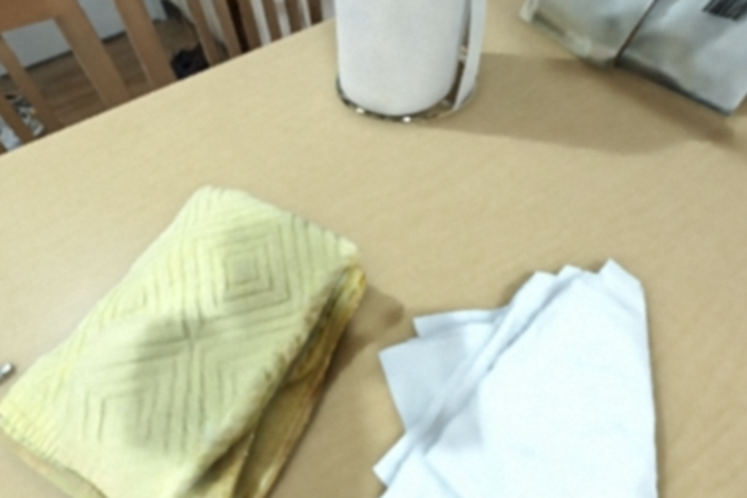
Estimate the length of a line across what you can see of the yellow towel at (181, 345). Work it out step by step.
Real size ≈ 16.8 cm
Edges: (110, 290), (299, 436)
Apparent size = √((299 − 110)² + (436 − 290)²) = 239 px
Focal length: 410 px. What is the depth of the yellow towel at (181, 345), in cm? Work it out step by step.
Depth = focal length × real size ÷ apparent size = 410 × 16.8 ÷ 239 = 28.8 cm
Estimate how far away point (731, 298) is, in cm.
29.1
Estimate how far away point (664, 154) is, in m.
0.379
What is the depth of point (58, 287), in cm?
34.9
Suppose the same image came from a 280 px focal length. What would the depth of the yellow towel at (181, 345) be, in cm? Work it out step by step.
Depth = focal length × real size ÷ apparent size = 280 × 16.8 ÷ 239 = 19.7 cm
